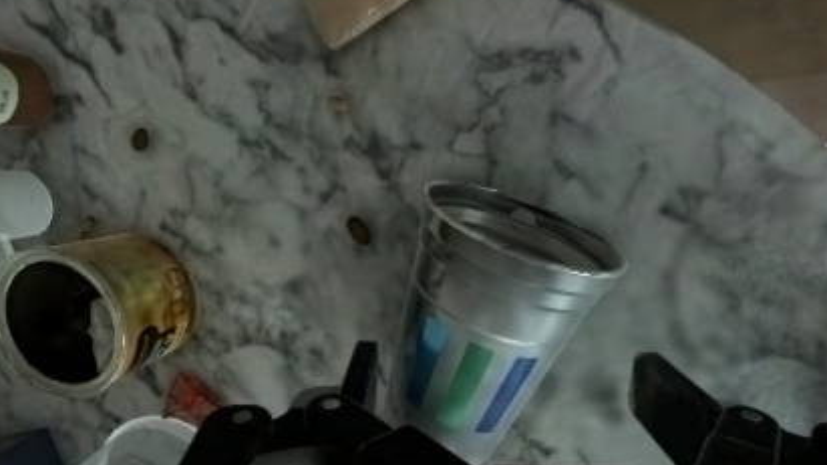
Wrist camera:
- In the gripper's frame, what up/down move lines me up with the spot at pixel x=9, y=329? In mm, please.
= down by 28
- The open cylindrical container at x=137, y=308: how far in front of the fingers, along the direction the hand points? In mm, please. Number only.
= 92
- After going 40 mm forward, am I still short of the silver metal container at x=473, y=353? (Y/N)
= N
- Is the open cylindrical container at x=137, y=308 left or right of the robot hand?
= left
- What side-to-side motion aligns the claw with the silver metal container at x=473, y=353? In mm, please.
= left by 7
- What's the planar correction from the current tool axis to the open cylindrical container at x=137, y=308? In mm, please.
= left by 183, down by 13
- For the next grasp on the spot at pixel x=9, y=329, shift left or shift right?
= left
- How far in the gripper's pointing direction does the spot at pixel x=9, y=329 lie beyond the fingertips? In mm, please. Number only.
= 102
